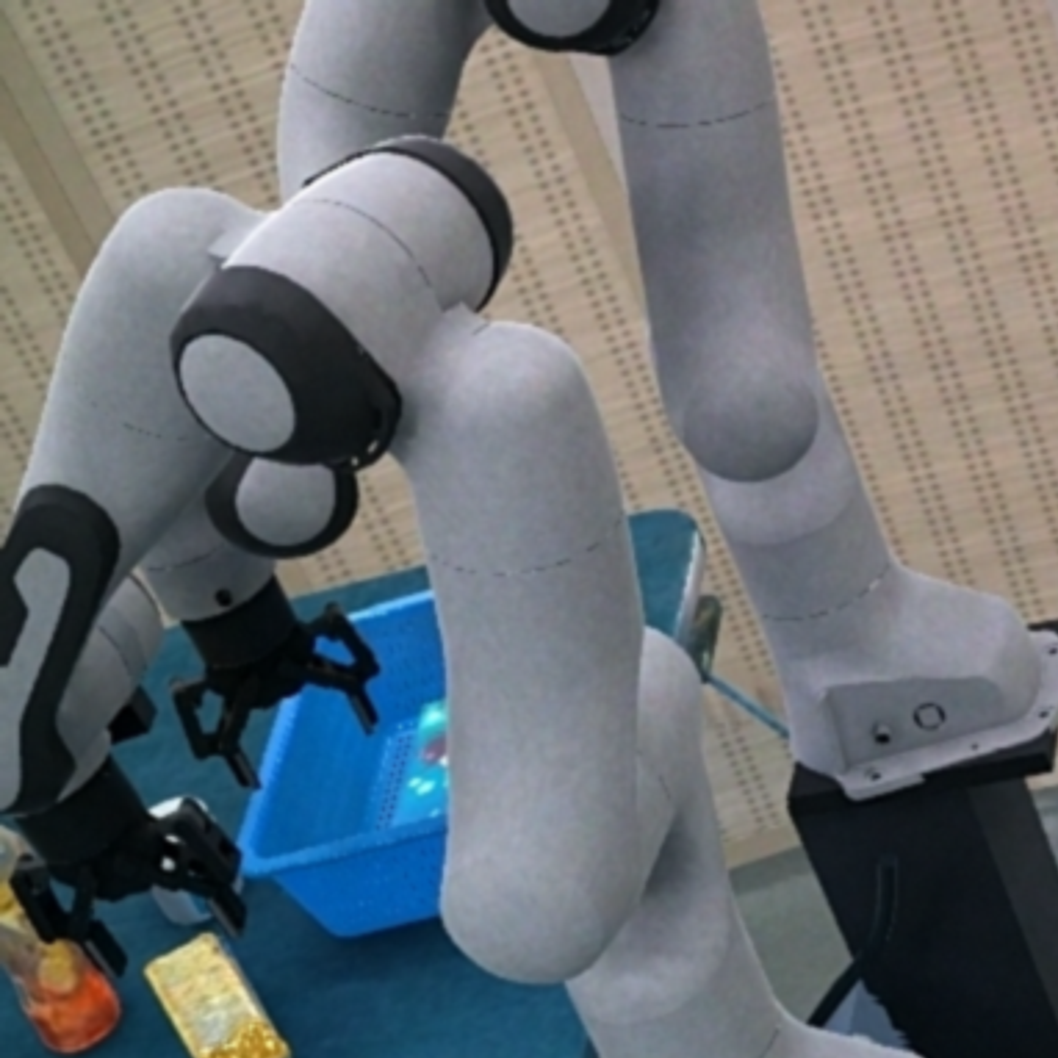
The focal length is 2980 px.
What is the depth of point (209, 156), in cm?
293.4
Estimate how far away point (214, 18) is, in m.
2.862
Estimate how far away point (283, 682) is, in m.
2.165
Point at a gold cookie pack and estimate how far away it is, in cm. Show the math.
Position in the image: (186, 992)
Endpoints: (183, 1038), (254, 997)
Apparent size = sqrt((254 - 183)^2 + (1038 - 997)^2) = 82 px
Physical size: about 5.6 cm
Distance from the camera = focal length * physical size / apparent size = 2980 * 5.6 / 82 = 203.5 cm
